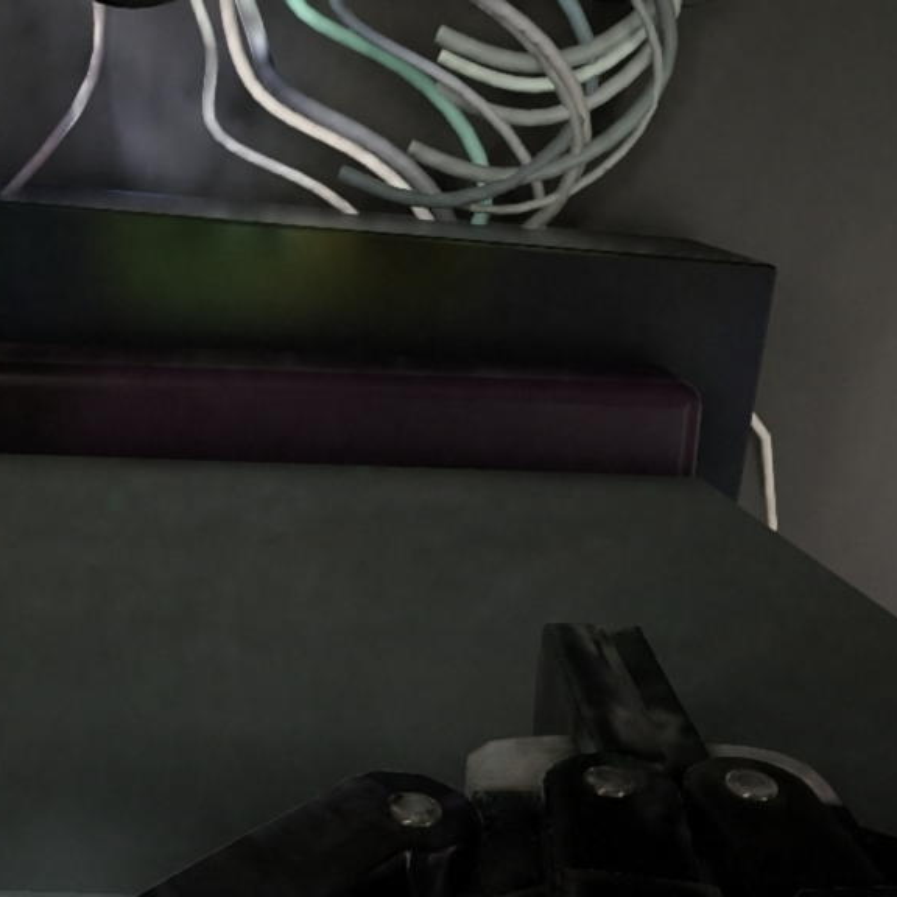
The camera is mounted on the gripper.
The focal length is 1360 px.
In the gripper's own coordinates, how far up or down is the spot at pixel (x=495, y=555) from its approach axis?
down: 0.024 m

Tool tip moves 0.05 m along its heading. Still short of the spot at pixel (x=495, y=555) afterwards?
yes

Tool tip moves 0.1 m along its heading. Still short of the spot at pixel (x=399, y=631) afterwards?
no

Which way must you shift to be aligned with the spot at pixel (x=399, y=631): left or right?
left

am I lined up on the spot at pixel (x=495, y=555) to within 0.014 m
no

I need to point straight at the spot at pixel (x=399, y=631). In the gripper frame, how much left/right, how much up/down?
left: 0.019 m and down: 0.019 m

